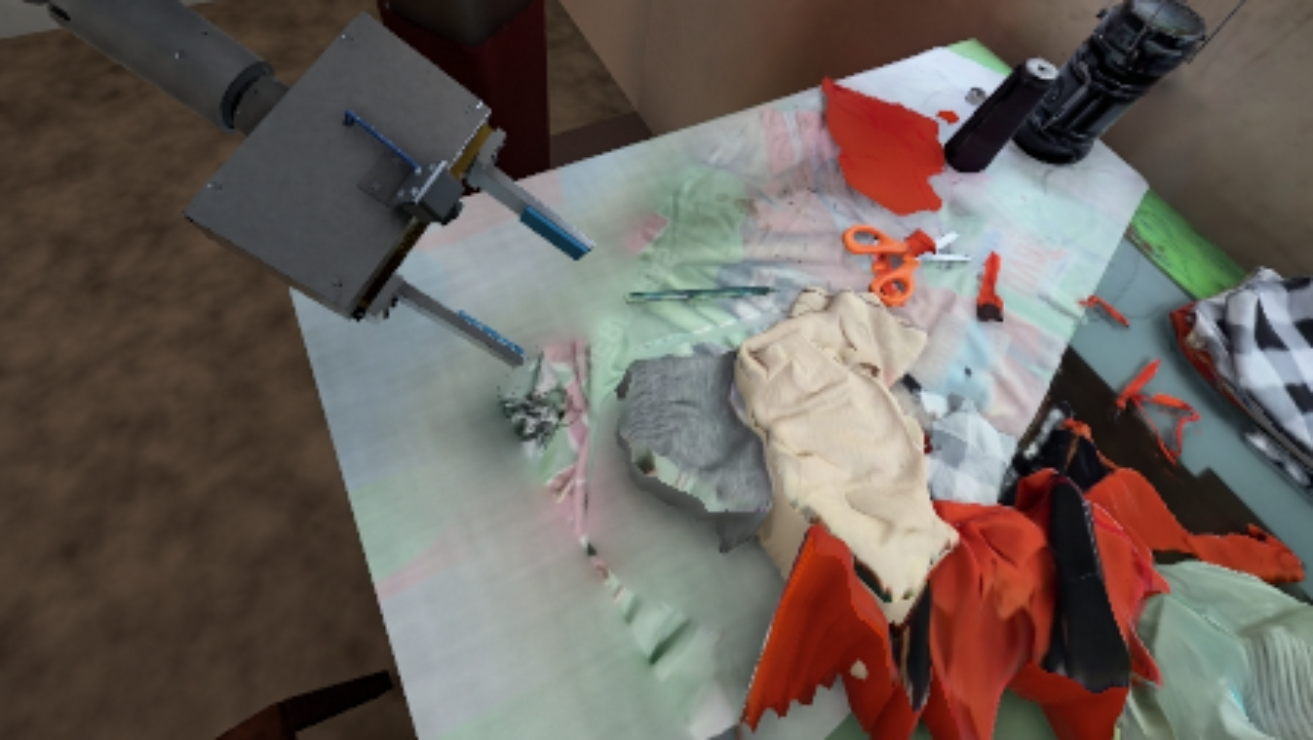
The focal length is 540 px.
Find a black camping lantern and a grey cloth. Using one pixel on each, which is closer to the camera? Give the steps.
Black camping lantern: at (1150, 39), depth ≈ 50.2 cm
Grey cloth: at (691, 463), depth ≈ 38.6 cm
Depths: 38.6 < 50.2
Answer: grey cloth
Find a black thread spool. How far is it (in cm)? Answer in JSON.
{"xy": [963, 147], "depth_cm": 57.7}
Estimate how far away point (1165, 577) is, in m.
0.393
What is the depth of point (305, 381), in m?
1.266
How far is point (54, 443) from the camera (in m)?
1.159
